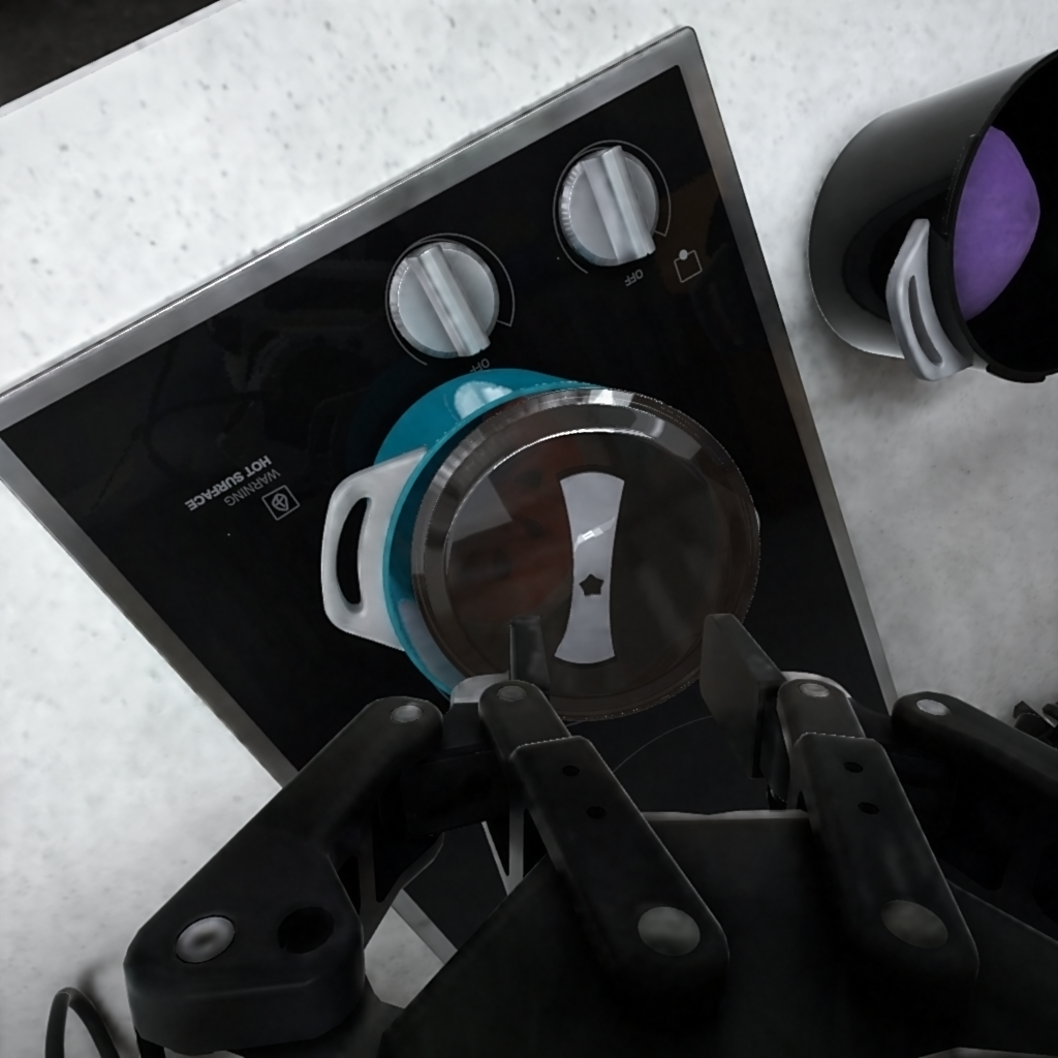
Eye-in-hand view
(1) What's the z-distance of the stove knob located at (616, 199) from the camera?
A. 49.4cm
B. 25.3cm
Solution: B.
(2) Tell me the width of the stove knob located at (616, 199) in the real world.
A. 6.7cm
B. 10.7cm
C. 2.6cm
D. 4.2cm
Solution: D.
